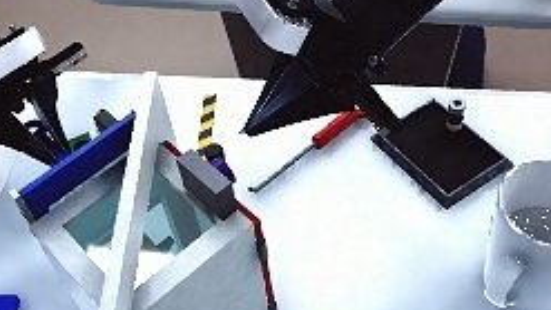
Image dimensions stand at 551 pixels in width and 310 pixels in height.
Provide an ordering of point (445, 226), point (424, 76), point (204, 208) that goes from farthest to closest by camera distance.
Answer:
point (424, 76)
point (445, 226)
point (204, 208)

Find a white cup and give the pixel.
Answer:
(536, 233)

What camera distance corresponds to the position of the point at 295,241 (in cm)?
70.5

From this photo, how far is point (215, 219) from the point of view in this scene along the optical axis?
0.516 metres

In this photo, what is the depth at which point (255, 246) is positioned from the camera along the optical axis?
533 millimetres

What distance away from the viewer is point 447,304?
0.652 m

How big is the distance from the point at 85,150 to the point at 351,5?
0.216m

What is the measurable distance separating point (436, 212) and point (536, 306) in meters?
0.135

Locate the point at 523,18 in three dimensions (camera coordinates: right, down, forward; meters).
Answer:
(0.302, -0.165, 0.943)

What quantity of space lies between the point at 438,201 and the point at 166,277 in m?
0.325

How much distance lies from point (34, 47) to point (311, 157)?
29.4 centimetres

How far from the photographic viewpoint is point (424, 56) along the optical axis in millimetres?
1201

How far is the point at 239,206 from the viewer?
0.525 m

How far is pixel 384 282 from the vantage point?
67.0 cm

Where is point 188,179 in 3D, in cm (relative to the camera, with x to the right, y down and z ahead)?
(-6.1, 1.7, 51.7)

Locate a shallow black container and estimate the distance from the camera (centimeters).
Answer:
(442, 159), 74.3 centimeters

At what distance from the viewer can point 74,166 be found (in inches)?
20.79

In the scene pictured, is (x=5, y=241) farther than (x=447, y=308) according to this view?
Yes

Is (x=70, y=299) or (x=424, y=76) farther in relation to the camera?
(x=424, y=76)
